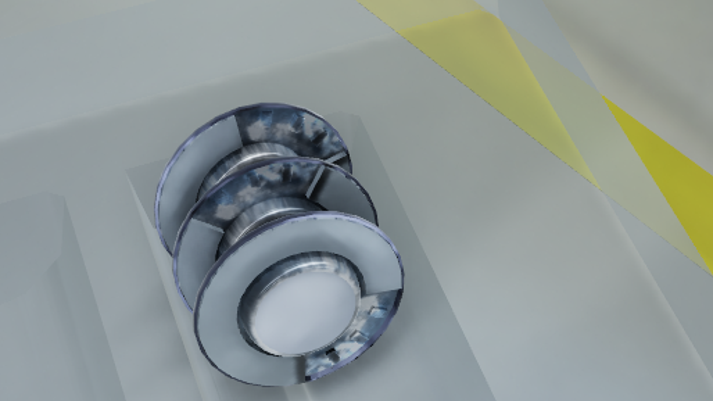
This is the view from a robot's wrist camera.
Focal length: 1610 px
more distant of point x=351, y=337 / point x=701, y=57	point x=701, y=57
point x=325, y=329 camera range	23.8 cm
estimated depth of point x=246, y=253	22.7 cm
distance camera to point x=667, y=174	27.6 cm
